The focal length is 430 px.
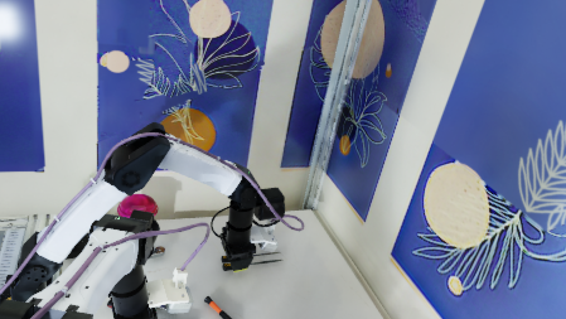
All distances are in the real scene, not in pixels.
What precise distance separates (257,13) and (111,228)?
0.677m

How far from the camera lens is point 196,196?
4.216ft

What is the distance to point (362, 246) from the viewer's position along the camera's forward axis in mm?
1175

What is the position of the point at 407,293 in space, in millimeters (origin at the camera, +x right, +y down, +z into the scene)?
(285, 304, 1004)

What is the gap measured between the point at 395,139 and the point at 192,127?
536 mm

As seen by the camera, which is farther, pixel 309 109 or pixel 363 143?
pixel 309 109

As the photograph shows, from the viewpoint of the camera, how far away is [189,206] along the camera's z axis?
4.251ft

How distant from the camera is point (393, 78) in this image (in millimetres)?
1031

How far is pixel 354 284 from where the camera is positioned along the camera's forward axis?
113.9 centimetres

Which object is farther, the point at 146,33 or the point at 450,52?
the point at 146,33

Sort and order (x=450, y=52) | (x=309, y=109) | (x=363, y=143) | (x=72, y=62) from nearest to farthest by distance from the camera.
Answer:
1. (x=450, y=52)
2. (x=72, y=62)
3. (x=363, y=143)
4. (x=309, y=109)

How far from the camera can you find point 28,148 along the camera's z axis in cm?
104.5

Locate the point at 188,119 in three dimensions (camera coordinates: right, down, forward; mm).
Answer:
(-256, -110, 1150)

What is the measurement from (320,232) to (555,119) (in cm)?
76.3

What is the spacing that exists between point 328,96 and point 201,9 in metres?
0.449

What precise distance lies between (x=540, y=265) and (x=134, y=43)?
934 millimetres

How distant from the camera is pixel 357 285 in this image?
1.137m

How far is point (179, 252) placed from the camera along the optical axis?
111.9cm

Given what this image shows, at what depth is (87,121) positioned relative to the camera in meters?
1.061

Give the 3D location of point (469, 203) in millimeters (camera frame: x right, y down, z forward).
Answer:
(355, 83, 828)

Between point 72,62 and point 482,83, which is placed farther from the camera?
point 72,62

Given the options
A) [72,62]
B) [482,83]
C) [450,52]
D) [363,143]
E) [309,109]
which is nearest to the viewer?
[482,83]

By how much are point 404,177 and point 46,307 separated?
0.779m
